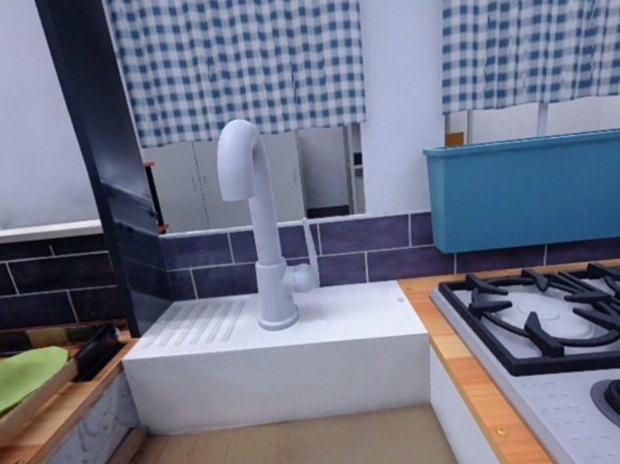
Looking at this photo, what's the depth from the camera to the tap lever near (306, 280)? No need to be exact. about 0.32 m
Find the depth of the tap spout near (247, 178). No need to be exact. about 0.21 m
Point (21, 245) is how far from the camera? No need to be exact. about 0.36 m
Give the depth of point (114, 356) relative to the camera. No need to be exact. about 0.31 m
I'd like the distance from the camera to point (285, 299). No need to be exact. about 0.32 m
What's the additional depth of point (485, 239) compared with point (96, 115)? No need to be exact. about 0.06 m
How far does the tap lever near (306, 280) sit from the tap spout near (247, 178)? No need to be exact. about 0.15 m
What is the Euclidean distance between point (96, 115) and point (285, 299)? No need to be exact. about 0.28 m
